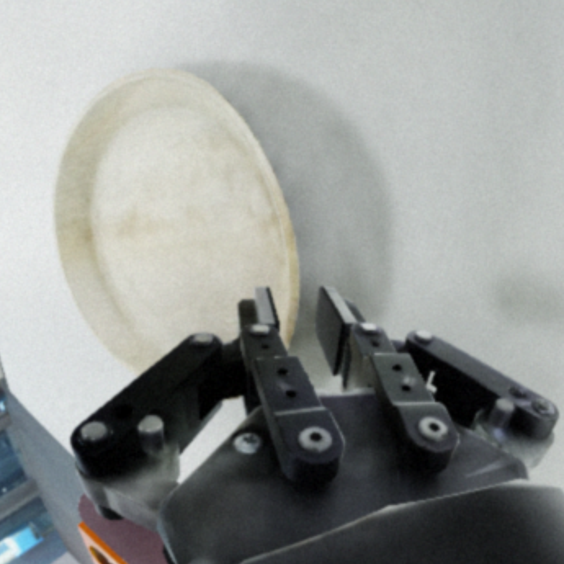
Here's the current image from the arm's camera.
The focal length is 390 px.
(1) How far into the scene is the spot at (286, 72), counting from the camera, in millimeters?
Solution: 203mm
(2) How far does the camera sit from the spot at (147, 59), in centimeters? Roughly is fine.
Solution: 25cm
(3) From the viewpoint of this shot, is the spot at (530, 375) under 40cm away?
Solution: yes
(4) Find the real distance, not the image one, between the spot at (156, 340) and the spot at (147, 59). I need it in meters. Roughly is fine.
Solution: 0.23m
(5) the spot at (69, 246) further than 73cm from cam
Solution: no
